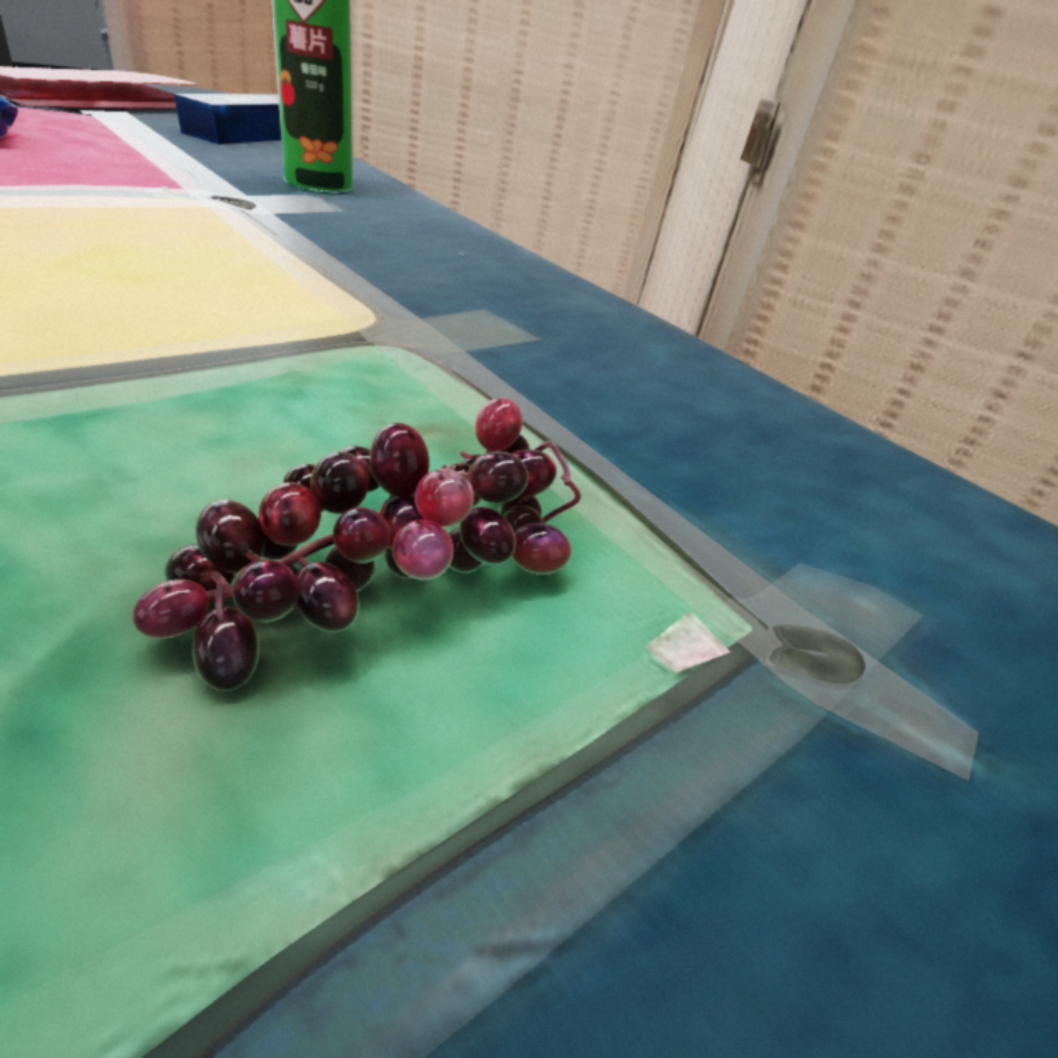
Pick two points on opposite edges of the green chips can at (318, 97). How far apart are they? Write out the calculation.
True span ~ 6.5 cm
Edges: (278, 98), (351, 97)
Span in the image = sqrt((351 - 278)**2 + (98 - 97)**2) = 73 px
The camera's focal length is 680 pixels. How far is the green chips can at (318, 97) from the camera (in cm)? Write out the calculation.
Distance from the camera = focal length * true span / span in the image = 680 * 6.5 / 73 = 60.5 cm
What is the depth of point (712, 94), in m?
0.845
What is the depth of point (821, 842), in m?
0.196
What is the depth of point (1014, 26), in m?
0.437
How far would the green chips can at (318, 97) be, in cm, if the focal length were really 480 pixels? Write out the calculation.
Distance from the camera = focal length * true span / span in the image = 480 * 6.5 / 73 = 42.7 cm
